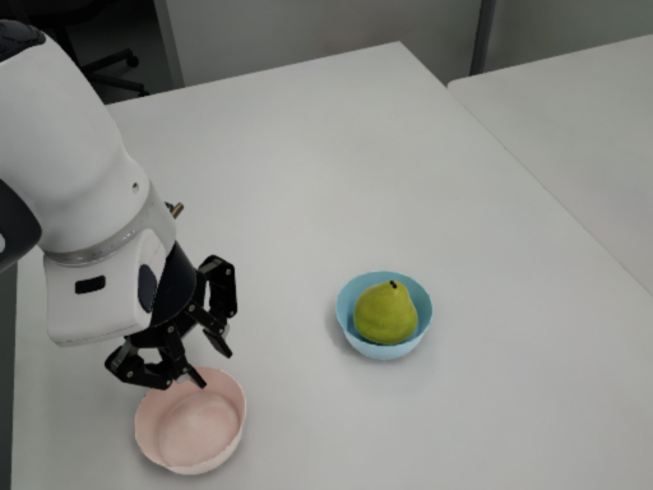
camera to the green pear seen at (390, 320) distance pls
around 26.8 inches
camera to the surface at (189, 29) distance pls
around 63.5 inches
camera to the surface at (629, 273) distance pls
around 30.9 inches
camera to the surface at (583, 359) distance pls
around 27.4 inches
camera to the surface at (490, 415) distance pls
around 25.6 inches
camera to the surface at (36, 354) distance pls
around 29.0 inches
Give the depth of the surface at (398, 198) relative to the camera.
around 36.0 inches
